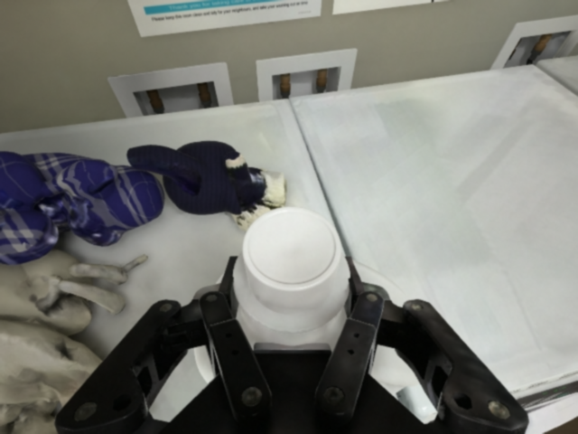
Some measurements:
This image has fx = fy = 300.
Input: If you measured from the camera, would pixel (x=466, y=26) or the navy cloth at (x=195, y=168) be closer?
Output: the navy cloth at (x=195, y=168)
Input: Which has the lower depth value, pixel (x=286, y=321) or pixel (x=367, y=49)?
Output: pixel (x=286, y=321)
Input: please estimate depth for pixel (x=238, y=92)
Output: 81.9 cm
